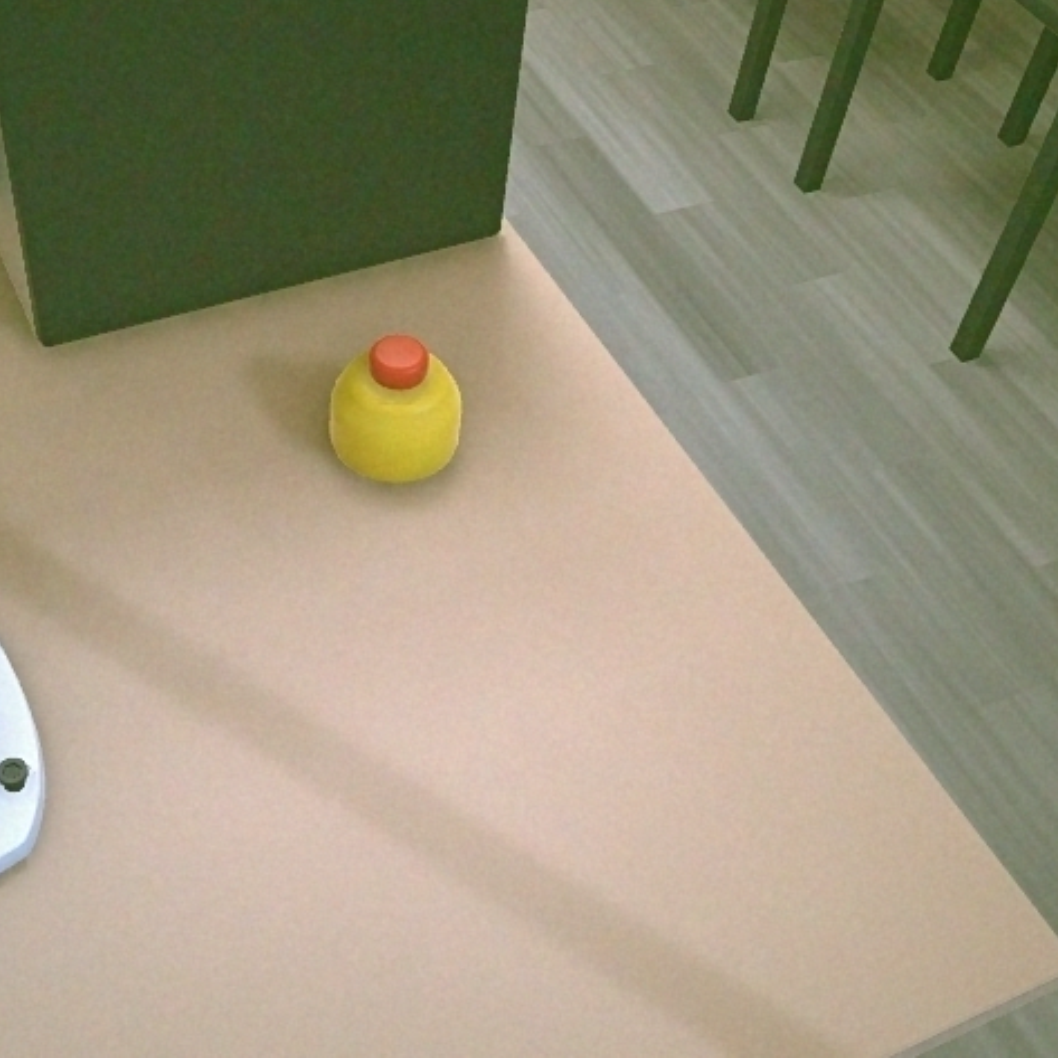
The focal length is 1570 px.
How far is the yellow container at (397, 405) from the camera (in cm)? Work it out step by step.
Physical span ≈ 7.0 cm
Edge pixels: (395, 333), (395, 483)
Span in the image = 483 − 333 = 150 px
Distance from the camera = focal length × physical span ÷ span in the image = 1570 × 7.0 ÷ 150 = 73.3 cm
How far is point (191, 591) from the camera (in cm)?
69.1
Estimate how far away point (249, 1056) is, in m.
0.555
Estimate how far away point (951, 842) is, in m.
0.628
